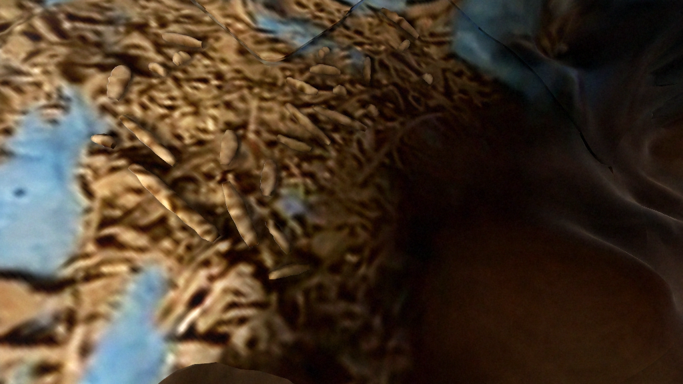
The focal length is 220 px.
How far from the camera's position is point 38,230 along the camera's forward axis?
8.3 centimetres

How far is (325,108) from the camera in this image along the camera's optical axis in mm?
120

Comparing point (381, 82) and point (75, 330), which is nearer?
point (75, 330)

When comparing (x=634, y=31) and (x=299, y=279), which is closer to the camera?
(x=299, y=279)

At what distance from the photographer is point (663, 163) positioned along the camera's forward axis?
0.634ft

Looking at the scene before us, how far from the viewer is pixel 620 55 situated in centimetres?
14.7

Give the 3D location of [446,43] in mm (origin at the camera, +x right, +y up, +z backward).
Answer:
(76, 107, -156)

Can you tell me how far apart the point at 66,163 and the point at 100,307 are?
0.197ft

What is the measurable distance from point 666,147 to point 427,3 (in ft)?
0.83

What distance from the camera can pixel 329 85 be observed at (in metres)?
0.13

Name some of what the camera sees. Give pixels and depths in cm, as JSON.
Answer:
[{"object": "clay trimming", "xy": [180, 205], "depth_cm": 9.2}]

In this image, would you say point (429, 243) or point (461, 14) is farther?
point (461, 14)

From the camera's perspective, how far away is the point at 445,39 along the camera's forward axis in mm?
156

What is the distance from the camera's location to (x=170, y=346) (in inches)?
3.29

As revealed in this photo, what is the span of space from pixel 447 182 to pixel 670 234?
12.3 cm

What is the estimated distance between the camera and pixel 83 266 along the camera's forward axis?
8.3cm

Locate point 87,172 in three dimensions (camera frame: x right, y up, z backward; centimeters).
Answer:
(-10.5, 0.8, -9.0)

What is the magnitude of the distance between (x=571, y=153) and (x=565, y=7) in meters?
0.10
